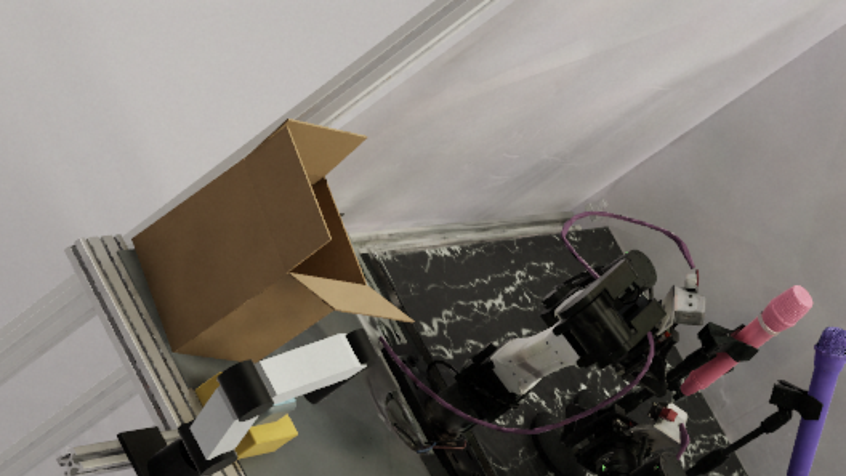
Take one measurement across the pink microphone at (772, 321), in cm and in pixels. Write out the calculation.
Actual size ≈ 10.8 cm
Edges: (749, 344), (805, 290)
Size in the image = √((805 - 749)² + (344 - 290)²) = 78 px
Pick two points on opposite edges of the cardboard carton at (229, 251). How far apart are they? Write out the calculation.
Actual size ≈ 25.9 cm
Edges: (144, 274), (342, 222)
Size in the image = √((342 - 144)² + (274 - 222)²) = 205 px
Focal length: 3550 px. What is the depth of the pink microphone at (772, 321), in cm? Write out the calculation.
Depth = focal length × actual size / size in the image = 3550 × 10.8 / 78 = 491.5 cm
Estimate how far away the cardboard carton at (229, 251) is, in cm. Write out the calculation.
Depth = focal length × actual size / size in the image = 3550 × 25.9 / 205 = 448.5 cm
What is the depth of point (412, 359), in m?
4.82
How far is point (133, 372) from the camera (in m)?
4.39
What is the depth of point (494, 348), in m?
4.75
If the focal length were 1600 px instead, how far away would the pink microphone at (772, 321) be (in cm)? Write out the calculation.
Depth = focal length × actual size / size in the image = 1600 × 10.8 / 78 = 221.5 cm
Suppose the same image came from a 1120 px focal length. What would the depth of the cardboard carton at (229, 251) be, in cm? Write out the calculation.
Depth = focal length × actual size / size in the image = 1120 × 25.9 / 205 = 141.5 cm
